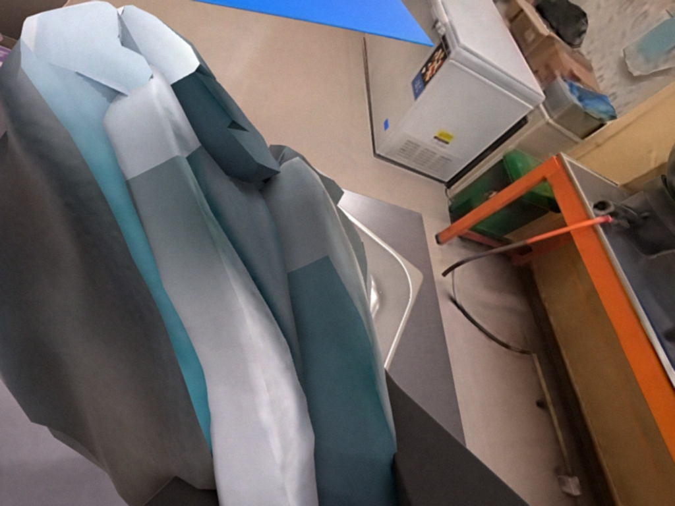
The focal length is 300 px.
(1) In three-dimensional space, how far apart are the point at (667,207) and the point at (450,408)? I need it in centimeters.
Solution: ~143.3 cm
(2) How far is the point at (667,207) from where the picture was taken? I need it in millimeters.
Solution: The point at (667,207) sits about 1225 mm away.
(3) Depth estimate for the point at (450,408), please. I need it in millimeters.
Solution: 504 mm.
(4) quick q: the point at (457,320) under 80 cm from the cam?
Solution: No.
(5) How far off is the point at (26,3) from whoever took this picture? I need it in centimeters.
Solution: 123.0 cm, roughly.
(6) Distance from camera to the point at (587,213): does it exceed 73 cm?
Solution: Yes.
